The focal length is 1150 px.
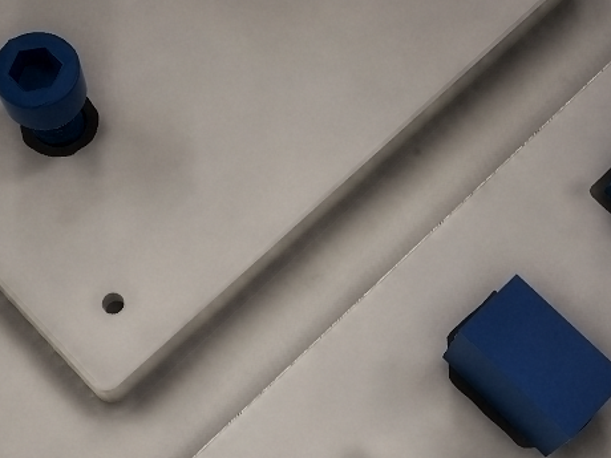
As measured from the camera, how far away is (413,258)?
18.2 cm

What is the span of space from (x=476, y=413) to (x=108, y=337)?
57 millimetres

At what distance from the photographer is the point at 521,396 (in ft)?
0.524

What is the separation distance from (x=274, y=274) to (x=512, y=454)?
0.048 meters

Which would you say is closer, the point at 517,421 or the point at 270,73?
the point at 517,421

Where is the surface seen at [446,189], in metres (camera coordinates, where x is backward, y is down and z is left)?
(-0.195, -0.007, -0.024)

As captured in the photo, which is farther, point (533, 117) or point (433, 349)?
point (533, 117)

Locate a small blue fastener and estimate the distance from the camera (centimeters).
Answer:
(37,71), 17.6 centimeters

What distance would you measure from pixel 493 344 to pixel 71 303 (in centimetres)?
6.5

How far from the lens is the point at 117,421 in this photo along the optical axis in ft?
0.593

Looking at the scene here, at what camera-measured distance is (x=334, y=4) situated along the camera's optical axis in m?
0.197

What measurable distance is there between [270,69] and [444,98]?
1.17 inches

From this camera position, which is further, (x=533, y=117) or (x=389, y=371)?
(x=533, y=117)

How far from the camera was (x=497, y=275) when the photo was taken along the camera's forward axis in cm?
18.1

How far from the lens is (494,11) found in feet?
0.648

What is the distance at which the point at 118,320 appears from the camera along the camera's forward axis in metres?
0.177

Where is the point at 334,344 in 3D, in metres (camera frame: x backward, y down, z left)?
(-0.177, 0.018, -0.004)

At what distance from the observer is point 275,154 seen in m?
0.187
